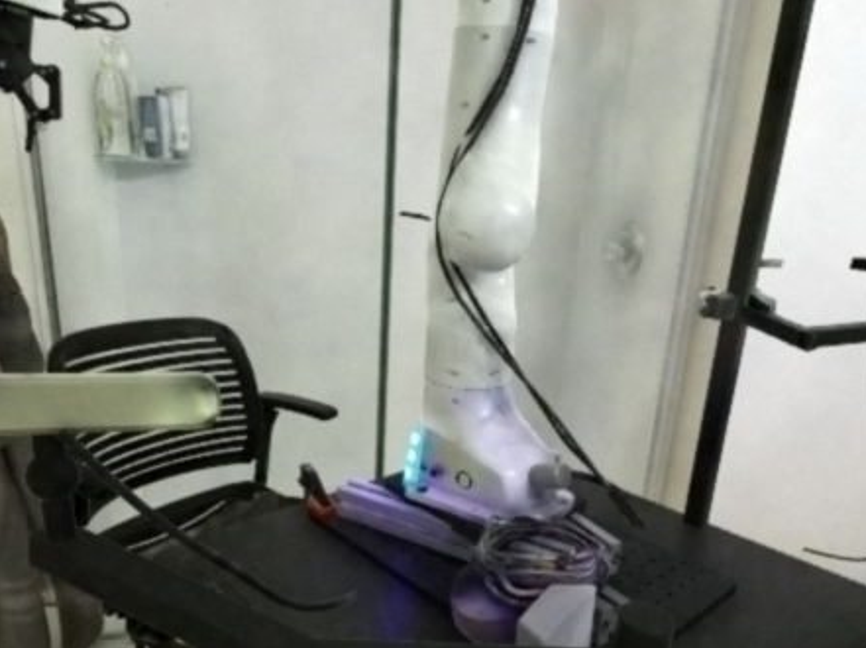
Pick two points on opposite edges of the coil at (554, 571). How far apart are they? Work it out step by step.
True size ~ 13.2 cm
Opposite edges: (477, 542), (602, 589)
Apparent size = sqrt((602 - 477)**2 + (589 - 542)**2) = 134 px
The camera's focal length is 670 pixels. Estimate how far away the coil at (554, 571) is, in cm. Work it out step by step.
Depth = focal length * true size / apparent size = 670 * 13.2 / 134 = 66.0 cm
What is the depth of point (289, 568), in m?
0.800
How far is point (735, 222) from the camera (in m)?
1.541
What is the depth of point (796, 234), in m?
1.531
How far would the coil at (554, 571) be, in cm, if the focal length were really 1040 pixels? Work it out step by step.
Depth = focal length * true size / apparent size = 1040 * 13.2 / 134 = 102.4 cm
